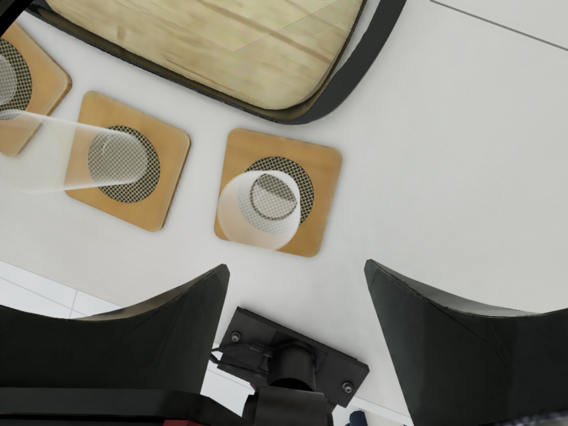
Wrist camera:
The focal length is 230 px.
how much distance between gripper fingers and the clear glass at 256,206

roughly 0.173 meters

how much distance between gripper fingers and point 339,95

roughly 0.188 meters

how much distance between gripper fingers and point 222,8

roughly 0.303 meters

